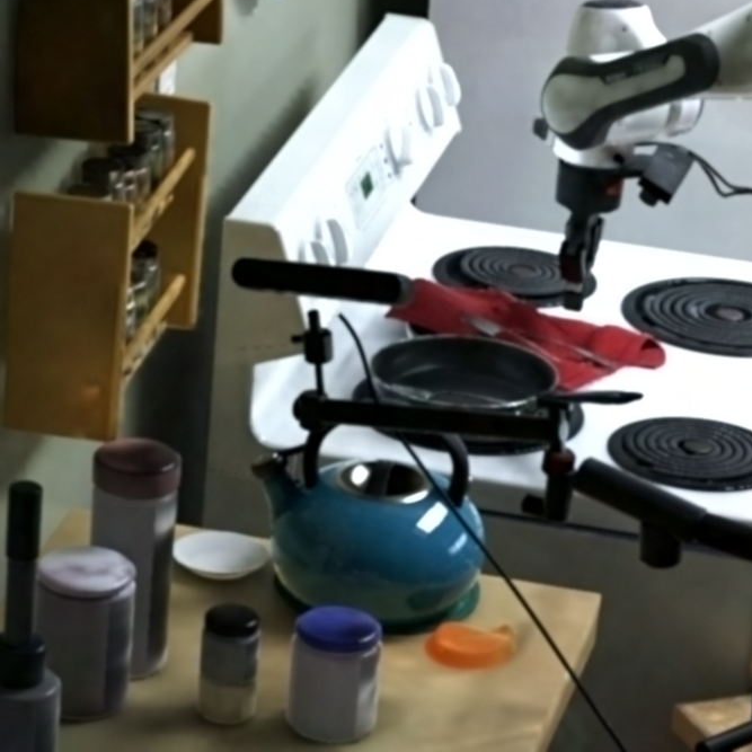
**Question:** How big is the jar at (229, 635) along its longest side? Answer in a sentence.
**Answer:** The longest visible dimension of the jar at (229, 635) is 0.11 metres.

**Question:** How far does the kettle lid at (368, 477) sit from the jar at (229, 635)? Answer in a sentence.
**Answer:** As the crow flies, the jar at (229, 635) to the kettle lid at (368, 477) is 0.34 metres.

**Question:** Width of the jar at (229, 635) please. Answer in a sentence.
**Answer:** The jar at (229, 635) is approximately 0.05 metres in width.

